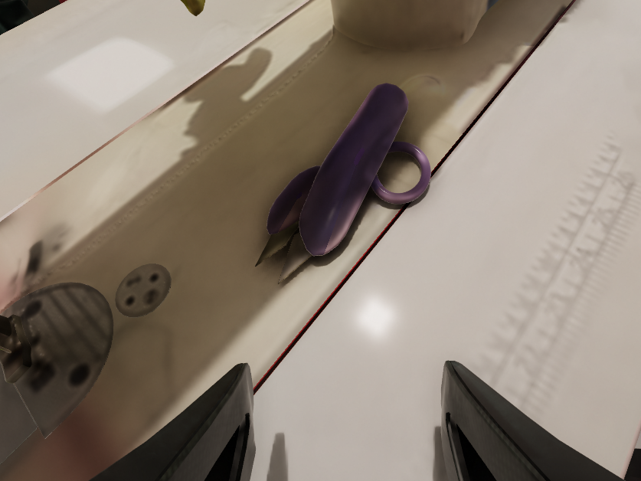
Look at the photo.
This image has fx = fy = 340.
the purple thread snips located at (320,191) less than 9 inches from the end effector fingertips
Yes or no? Yes
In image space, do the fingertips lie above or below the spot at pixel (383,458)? Above
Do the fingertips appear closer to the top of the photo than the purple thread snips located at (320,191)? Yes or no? No
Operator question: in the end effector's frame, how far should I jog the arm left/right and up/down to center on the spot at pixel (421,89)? 2.0 inches right / 3.0 inches up
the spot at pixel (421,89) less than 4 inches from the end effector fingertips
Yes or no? No
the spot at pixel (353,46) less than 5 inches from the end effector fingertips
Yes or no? No
